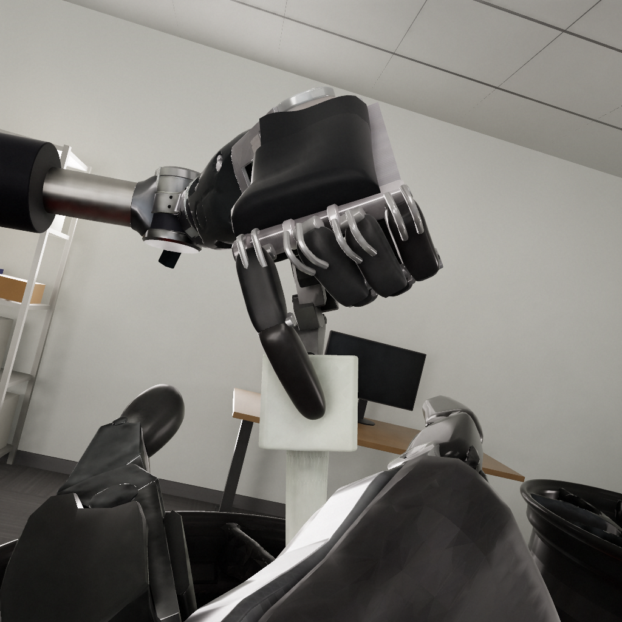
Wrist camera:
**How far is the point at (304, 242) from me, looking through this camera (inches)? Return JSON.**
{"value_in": 7.6}

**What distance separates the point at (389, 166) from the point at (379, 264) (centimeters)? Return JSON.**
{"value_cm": 4.5}

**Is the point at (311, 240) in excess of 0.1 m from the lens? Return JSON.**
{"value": true}

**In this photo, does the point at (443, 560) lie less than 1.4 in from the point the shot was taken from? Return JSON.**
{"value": false}

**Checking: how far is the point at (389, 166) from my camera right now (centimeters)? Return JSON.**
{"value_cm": 22.2}

